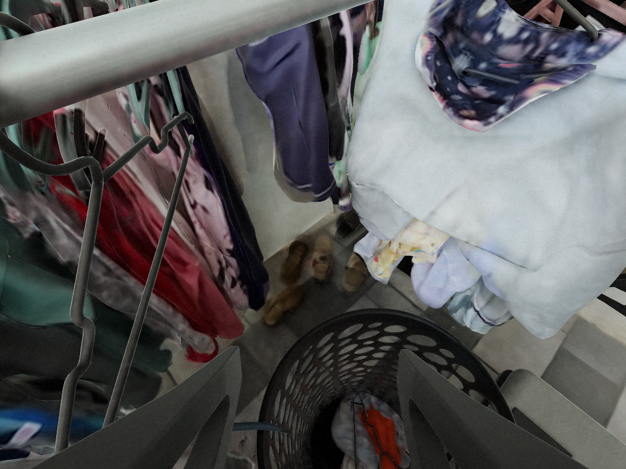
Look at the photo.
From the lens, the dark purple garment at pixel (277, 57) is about 40.8cm away.
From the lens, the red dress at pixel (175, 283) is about 53.2cm away.
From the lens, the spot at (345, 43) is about 41.6cm away.
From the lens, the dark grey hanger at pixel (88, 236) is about 15.6cm away.
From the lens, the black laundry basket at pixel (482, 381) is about 59.2cm away.
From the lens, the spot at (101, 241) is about 43.4cm away.
